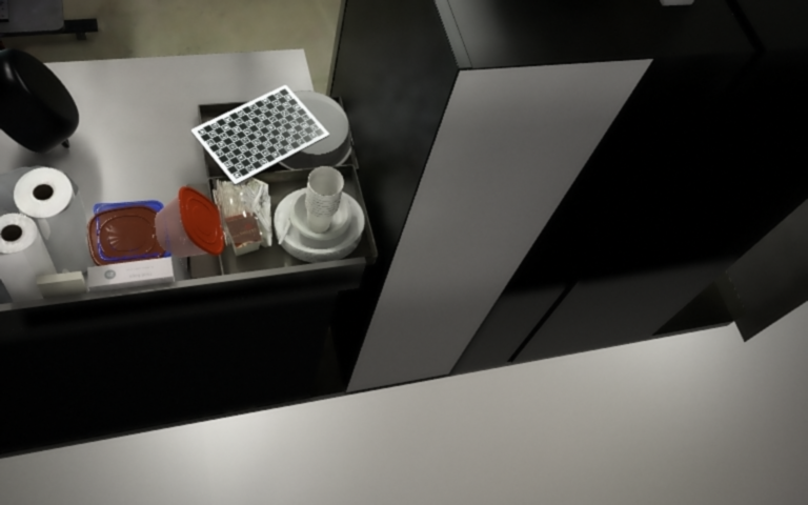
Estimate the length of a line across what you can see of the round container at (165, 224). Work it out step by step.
Real size ≈ 12.8 cm
Edges: (163, 207), (186, 256)
Size in pixels = √((186 - 163)² + (256 - 207)²) = 54 px
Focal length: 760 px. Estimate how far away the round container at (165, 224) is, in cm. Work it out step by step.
Depth = focal length · real size / size in pixels = 760 · 12.8 / 54 = 180.1 cm
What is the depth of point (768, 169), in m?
1.993
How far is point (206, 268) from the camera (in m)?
1.843
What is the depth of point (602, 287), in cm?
245.0
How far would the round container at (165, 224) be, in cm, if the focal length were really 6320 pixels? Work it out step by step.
Depth = focal length · real size / size in pixels = 6320 · 12.8 / 54 = 1498.1 cm
